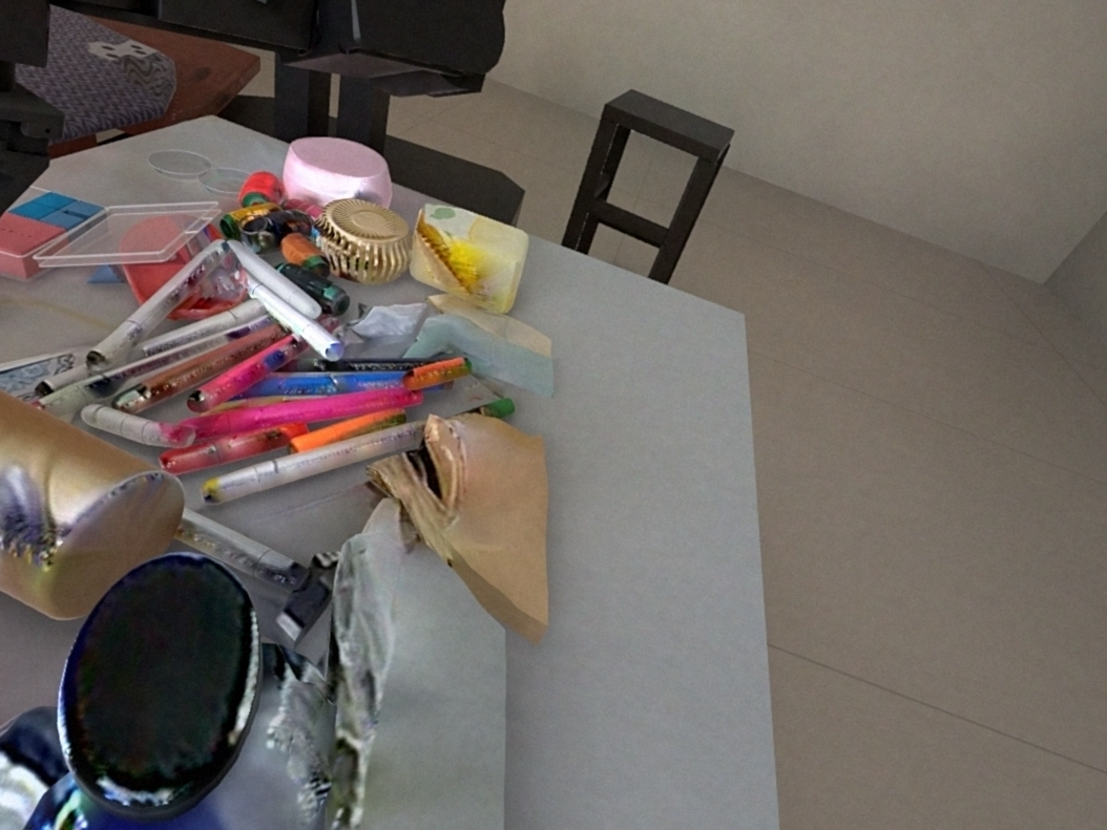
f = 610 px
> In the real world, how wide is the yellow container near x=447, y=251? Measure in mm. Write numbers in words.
Ninety-nine millimetres
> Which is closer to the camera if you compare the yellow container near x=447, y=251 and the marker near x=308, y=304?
The marker
